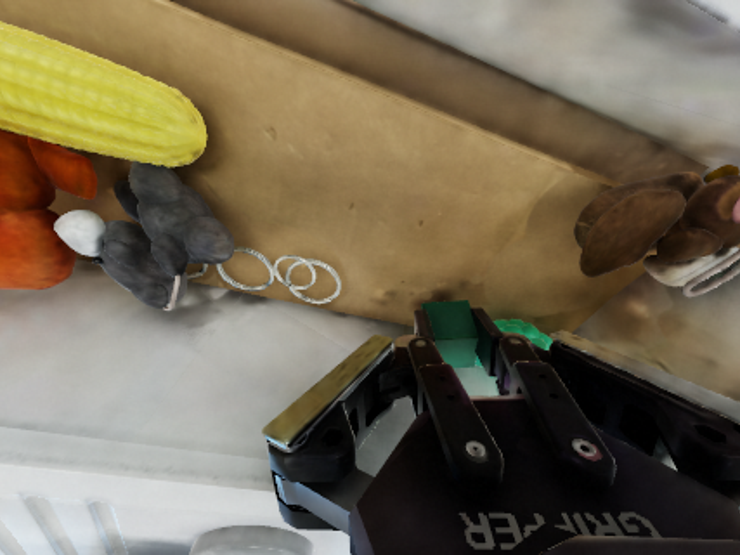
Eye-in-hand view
- How far off is the brown toy at (728, 215) from the gray plush toy at (158, 191)? Measure in centimetres. Answer in a sentence.
- The gray plush toy at (158, 191) and the brown toy at (728, 215) are 21.4 centimeters apart.
- How far would I have to move to get from pixel (584, 137) to pixel (162, 235) in a straight line? Measure in centimetres. Answer in a sentence.
- Measured point to point, pixel (584, 137) and pixel (162, 235) are 19.3 centimeters apart.
- camera to the yellow long toy at (97, 117) longer than camera to pixel (584, 137)? (Y/N)
- N
- Verify: pixel (557, 40) has smaller depth from the camera than pixel (205, 406). (Y/N)
- Y
- depth check: pixel (572, 212) beyond the brown toy at (728, 215)? (Y/N)
- Y
- Give me the range from the camera to the gray plush toy at (158, 191). Measure in centimetres. Answer in a sentence.
- As far as I can tell, the gray plush toy at (158, 191) is 11.8 centimeters from the camera.
